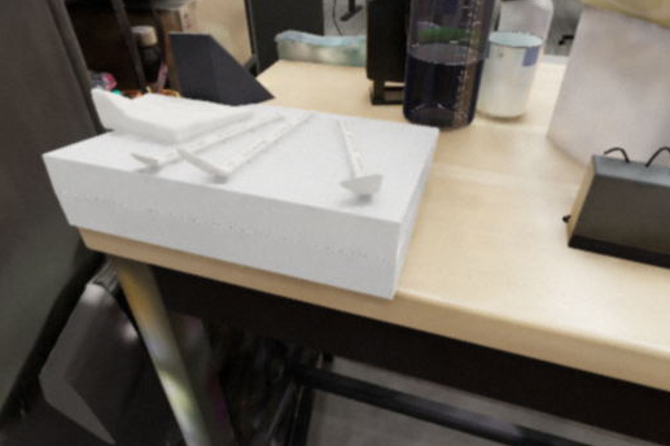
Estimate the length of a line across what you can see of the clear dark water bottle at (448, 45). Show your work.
Actual size ≈ 8.8 cm
Edges: (408, 42), (487, 48)
Size in the image = √((487 − 408)² + (48 − 42)²) = 79 px
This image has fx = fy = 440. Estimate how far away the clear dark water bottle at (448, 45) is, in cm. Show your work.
Distance = focal length × actual size / size in the image = 440 × 8.8 / 79 = 49.0 cm
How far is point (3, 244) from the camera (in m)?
0.593
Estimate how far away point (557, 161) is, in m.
0.489
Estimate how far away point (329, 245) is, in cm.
31.4
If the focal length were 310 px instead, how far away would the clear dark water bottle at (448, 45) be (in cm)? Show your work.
Distance = focal length × actual size / size in the image = 310 × 8.8 / 79 = 34.5 cm
